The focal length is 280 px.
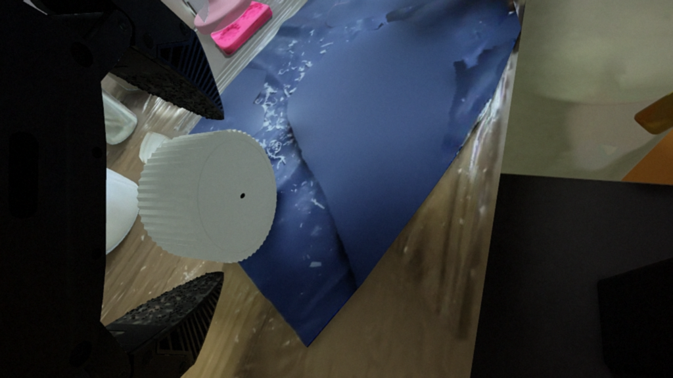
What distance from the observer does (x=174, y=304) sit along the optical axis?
133mm

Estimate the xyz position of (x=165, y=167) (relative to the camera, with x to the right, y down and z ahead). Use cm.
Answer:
(-9.7, -1.2, 15.8)

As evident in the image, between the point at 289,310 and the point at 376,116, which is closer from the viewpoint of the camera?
the point at 289,310

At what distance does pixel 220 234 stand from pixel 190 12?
412 millimetres

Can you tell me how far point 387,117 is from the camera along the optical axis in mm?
233

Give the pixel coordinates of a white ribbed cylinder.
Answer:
[217, 208]

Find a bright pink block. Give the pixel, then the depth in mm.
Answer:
(248, 27), 356 mm

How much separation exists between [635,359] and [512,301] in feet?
0.56

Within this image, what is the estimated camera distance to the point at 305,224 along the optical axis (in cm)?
21.3

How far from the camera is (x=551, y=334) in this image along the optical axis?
0.50 m

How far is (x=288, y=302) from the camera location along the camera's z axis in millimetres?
190

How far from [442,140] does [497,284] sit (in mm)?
489

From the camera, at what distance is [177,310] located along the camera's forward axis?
0.421 ft

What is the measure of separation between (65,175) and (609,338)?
69.1cm

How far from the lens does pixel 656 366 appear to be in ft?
1.17

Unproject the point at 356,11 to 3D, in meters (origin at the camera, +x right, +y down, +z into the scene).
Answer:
(0.022, -0.198, 0.310)

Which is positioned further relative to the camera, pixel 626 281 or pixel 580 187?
pixel 580 187

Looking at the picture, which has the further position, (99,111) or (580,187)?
(580,187)

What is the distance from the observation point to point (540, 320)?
1.694ft
